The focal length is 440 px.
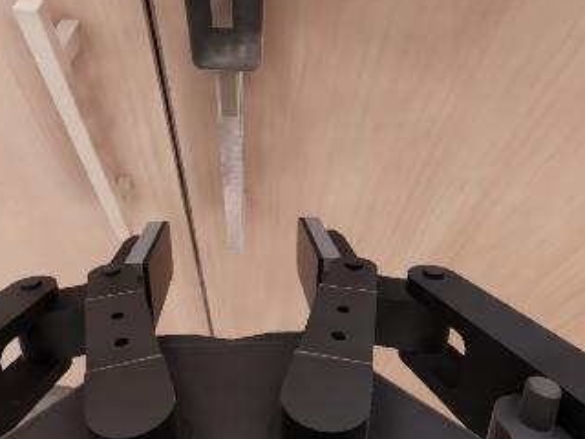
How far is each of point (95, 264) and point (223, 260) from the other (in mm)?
110

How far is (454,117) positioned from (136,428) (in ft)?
0.60

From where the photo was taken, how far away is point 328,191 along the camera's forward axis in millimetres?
243

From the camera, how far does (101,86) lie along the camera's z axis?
0.19 m

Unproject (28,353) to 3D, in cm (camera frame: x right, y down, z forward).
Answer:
(-6.5, 3.3, 9.9)

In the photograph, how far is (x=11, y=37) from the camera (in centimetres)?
17.1

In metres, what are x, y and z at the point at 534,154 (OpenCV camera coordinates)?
(0.108, -0.029, 0.214)

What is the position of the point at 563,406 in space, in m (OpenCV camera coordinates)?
(0.043, 0.030, 0.076)

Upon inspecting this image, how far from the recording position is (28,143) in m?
0.22

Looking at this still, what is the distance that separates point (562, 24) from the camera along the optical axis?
0.16 m

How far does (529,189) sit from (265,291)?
195mm

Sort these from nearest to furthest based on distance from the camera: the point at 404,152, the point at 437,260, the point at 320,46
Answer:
the point at 320,46 < the point at 404,152 < the point at 437,260

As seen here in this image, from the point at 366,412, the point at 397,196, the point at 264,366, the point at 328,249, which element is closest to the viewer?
the point at 366,412

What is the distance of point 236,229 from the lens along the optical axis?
0.23 meters

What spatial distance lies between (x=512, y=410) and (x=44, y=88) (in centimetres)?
21.3

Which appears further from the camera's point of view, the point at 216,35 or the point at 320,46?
the point at 320,46

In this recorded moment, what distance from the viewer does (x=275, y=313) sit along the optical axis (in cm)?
38.5

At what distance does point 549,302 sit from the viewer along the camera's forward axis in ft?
1.08

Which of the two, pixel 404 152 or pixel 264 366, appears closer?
pixel 264 366

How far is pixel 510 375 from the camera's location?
0.09 meters

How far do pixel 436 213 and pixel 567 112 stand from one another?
0.08 meters

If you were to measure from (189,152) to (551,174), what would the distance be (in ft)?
0.58

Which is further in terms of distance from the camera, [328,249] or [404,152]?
[404,152]
